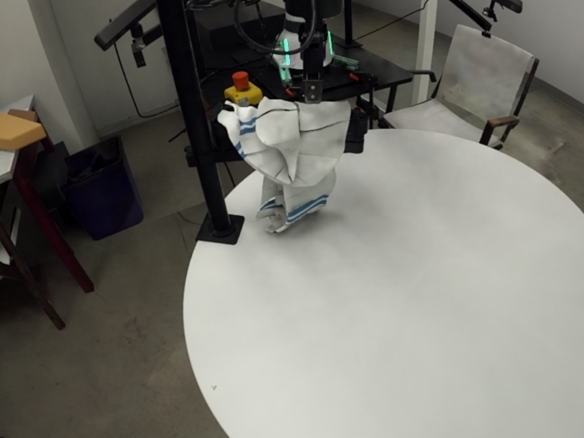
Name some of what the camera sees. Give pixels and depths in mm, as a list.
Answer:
- white cloth towel (279, 139): 489 mm
- white chair (493, 77): 1323 mm

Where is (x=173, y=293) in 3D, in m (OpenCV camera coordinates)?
(-0.494, 0.317, 1.445)

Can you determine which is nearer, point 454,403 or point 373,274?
point 454,403

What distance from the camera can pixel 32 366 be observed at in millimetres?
1164

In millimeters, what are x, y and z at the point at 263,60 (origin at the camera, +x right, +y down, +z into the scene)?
(-93, -522, 1115)

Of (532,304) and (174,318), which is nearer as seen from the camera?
(532,304)

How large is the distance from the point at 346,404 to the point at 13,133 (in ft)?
4.15

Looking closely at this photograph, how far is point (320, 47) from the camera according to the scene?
38.1cm

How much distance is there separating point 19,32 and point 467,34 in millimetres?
2049

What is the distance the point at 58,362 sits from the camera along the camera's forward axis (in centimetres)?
119.3

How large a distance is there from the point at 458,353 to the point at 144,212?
5.472 ft

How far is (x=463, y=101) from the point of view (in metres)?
1.51

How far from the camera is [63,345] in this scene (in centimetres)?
124.8

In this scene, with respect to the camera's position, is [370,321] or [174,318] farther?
[174,318]

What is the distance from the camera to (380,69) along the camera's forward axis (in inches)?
40.89

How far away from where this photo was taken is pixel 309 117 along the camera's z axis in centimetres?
49.5

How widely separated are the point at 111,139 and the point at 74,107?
1.321ft

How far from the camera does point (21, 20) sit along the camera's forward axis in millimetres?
1121
